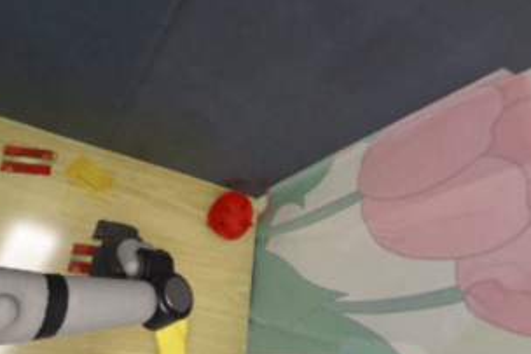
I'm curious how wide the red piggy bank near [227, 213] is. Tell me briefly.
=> Close to 10cm.
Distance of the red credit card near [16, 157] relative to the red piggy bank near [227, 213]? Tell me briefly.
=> Somewhere around 44cm.
